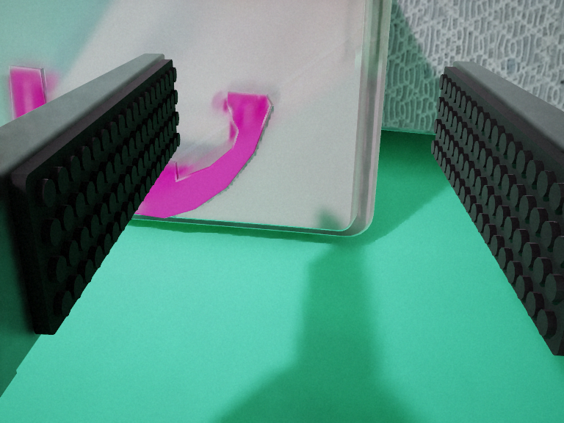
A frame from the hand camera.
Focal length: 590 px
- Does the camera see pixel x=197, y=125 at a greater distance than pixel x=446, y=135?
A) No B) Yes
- B
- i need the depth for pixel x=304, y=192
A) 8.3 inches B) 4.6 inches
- A
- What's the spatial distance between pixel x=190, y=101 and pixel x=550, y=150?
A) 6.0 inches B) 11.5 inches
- A
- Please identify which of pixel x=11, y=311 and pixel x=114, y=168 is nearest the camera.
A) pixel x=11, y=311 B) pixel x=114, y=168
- A
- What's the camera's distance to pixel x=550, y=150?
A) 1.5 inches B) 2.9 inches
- B
